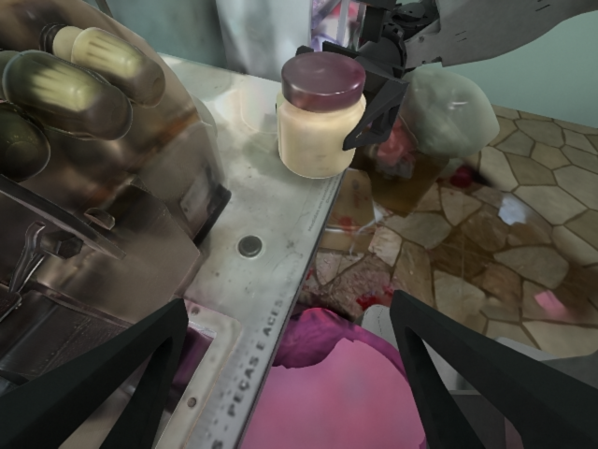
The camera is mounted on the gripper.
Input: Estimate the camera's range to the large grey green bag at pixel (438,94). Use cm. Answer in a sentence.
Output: The camera sees the large grey green bag at pixel (438,94) at a depth of 82.8 cm.
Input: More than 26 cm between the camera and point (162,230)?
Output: No.
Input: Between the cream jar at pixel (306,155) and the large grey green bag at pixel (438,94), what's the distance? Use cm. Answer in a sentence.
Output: The vector from the cream jar at pixel (306,155) to the large grey green bag at pixel (438,94) has a length of 79.4 cm.
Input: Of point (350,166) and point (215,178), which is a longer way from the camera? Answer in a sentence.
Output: Depth comparison of point (350,166) and point (215,178): the farther is point (350,166).
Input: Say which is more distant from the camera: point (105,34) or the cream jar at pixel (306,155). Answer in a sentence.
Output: Of point (105,34) and the cream jar at pixel (306,155), the camera is farther from the cream jar at pixel (306,155).
